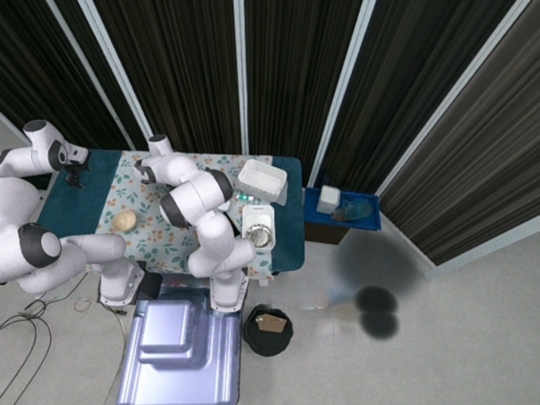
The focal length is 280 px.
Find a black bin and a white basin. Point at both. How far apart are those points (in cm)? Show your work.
Black bin: at (267, 348), depth ≈ 168.5 cm
White basin: at (262, 181), depth ≈ 163.2 cm
Offset in the image plane ≈ 99.0 cm
Depth offset = 168.5 - 163.2 = 5.3 cm
Straight-line distance = sqrt(offset in the image plane^2 + depth offset^2) = sqrt(99.0^2 + 5.3^2) = 99.1 cm
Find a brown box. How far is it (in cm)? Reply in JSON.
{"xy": [332, 237], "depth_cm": 214.6}
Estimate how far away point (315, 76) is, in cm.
151.6
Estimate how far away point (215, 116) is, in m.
1.979
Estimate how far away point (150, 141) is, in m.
1.123
